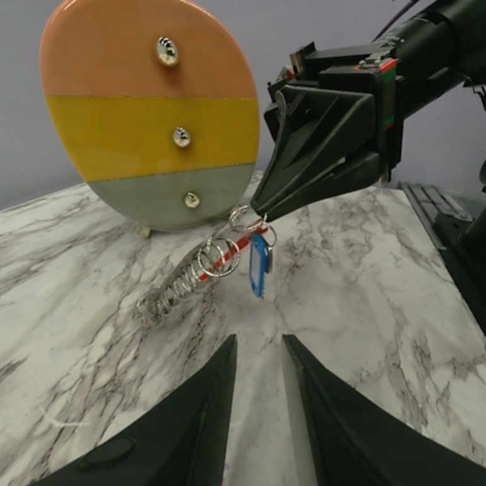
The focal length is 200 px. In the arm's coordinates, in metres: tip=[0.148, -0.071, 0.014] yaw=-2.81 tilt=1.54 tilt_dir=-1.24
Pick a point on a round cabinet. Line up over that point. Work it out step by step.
Round cabinet: at (186, 86)
Going straight down, the gripper lands at: (257, 389)
Offset right in the picture ≈ -0.082 m
Offset up in the picture ≈ 0.226 m
Picture right, in the arm's axes = (cos(yaw), sin(yaw)) = (cos(-2.81), sin(-2.81)) = (-0.946, -0.326)
Picture up, in the arm's axes = (-sin(yaw), cos(yaw)) = (0.326, -0.946)
Move = offset right × picture right + offset up × picture up = -0.082 × (-0.946, -0.326) + 0.226 × (0.326, -0.946) = (0.151, -0.187) m
Goal = tip + move = (0.148, -0.071) + (0.151, -0.187) = (0.299, -0.258) m
Length of the move = √(0.151² + (-0.187)²) = 0.240 m
Lined up already (within 0.02 m)? 0.240 ≥ 0.02, so no
